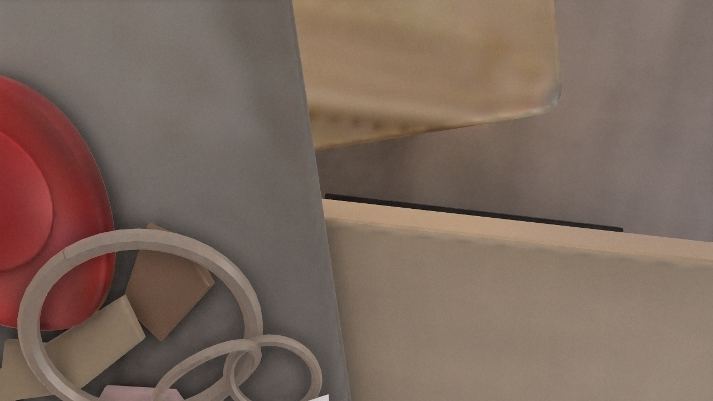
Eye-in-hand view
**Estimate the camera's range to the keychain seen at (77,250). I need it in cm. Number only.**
8.9

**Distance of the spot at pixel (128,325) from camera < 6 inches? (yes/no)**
yes

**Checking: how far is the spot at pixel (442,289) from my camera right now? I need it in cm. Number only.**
13.3

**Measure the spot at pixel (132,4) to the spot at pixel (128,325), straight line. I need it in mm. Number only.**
45

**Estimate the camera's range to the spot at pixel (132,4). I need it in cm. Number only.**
10.0

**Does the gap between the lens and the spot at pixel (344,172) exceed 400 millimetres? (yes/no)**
yes

